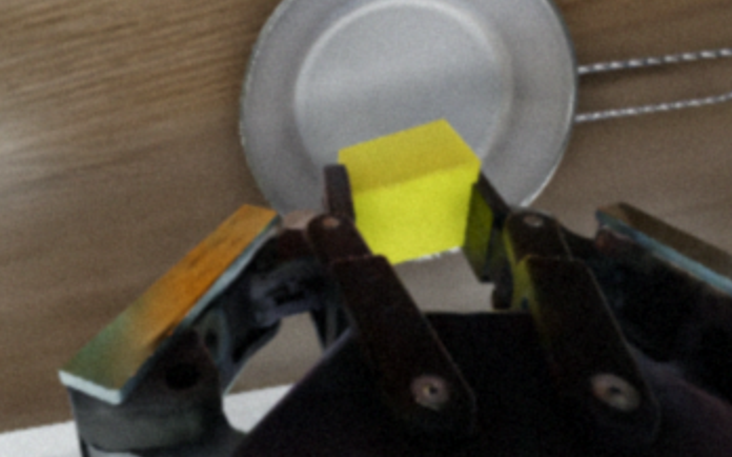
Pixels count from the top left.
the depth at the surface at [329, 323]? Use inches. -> 4.4
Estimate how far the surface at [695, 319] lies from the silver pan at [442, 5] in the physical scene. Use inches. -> 5.9
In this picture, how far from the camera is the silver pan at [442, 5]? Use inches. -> 8.3
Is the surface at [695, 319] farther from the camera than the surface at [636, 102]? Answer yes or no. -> No
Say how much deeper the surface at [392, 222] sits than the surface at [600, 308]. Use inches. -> 2.4
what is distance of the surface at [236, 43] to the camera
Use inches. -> 8.2
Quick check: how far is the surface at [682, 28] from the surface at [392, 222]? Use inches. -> 6.6
